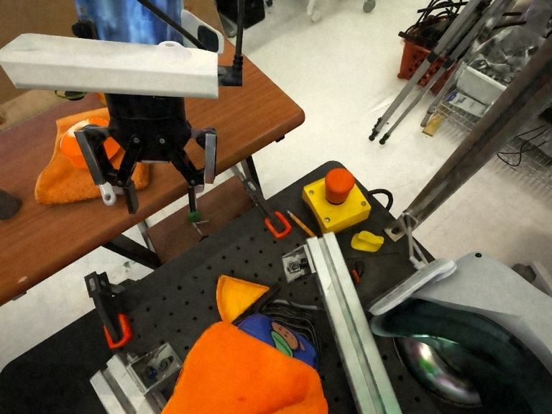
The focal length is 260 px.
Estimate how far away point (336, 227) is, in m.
0.371
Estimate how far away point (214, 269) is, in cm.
39.2
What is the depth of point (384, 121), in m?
1.203
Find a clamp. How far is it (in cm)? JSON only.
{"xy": [114, 334], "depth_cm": 34.8}
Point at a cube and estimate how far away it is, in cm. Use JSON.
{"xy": [263, 332], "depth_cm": 22.4}
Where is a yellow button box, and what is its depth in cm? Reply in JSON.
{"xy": [336, 207], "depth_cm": 37.0}
